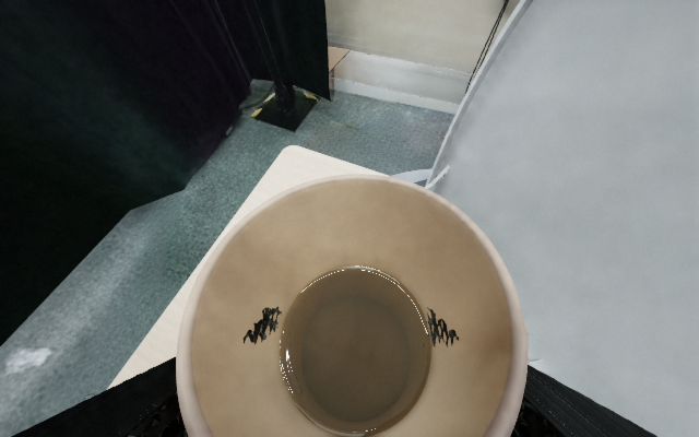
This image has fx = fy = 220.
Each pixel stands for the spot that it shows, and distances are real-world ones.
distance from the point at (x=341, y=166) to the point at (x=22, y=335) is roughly 161.1 cm
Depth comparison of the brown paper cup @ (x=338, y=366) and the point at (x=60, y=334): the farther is the point at (x=60, y=334).
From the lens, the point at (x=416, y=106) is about 141.4 cm away.
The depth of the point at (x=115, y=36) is 80.1 cm.
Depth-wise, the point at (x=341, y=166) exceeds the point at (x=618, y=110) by 39.3 cm.
